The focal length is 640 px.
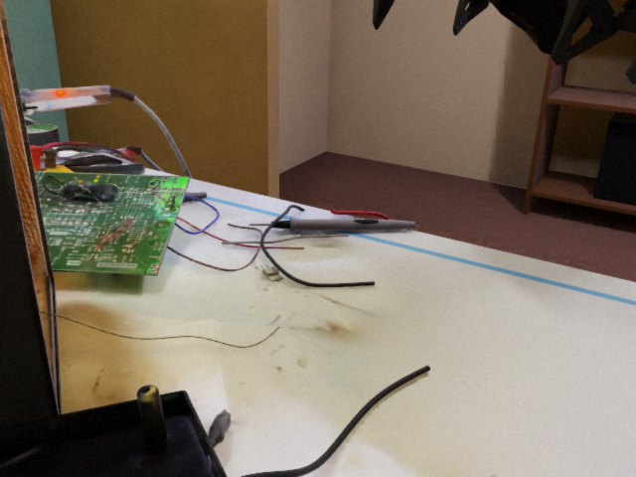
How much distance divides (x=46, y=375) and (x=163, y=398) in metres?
0.063

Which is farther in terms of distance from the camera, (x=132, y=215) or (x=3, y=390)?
(x=132, y=215)

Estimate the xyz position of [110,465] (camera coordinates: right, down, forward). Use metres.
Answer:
(-0.102, 0.111, 0.314)

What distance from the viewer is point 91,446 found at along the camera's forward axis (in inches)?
12.98

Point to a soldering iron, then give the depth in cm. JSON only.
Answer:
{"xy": [78, 97], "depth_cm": 69.5}

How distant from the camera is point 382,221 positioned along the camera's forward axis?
60.9 centimetres

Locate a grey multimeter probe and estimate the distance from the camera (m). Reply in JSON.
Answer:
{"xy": [303, 224], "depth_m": 0.600}

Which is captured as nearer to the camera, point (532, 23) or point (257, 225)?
point (257, 225)

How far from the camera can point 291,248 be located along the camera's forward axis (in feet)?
1.869

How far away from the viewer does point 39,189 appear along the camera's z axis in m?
0.571

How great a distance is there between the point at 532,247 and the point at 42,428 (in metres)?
2.369

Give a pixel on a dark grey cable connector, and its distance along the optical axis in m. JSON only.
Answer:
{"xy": [220, 425], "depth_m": 0.331}

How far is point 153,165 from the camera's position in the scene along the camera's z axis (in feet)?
2.569

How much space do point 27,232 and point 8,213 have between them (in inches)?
7.04

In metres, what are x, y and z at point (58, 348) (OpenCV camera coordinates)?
(-0.168, 0.071, 0.413)

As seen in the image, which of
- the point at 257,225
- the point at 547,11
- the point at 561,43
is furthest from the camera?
the point at 547,11

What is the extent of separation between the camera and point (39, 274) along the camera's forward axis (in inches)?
18.19

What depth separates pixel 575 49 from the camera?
2.134 ft

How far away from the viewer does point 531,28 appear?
1.026m

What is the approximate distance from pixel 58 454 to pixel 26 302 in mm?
83
